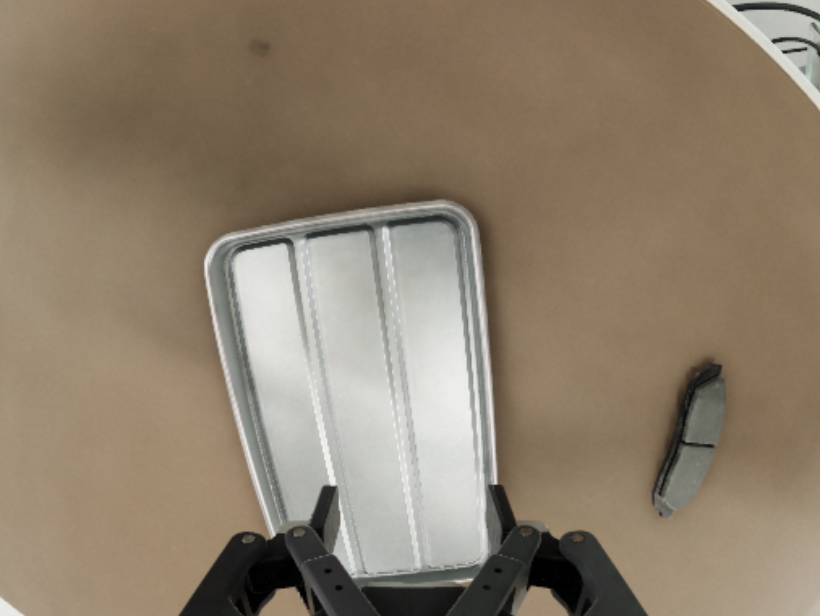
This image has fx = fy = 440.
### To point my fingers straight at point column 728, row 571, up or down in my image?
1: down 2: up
1: down

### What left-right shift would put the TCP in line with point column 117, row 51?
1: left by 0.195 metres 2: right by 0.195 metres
1: left by 0.195 metres

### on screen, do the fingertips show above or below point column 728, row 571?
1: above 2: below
1: above

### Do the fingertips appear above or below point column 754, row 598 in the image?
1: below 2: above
2: above

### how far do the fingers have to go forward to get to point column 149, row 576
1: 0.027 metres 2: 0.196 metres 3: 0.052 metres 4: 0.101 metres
3: 0.052 metres

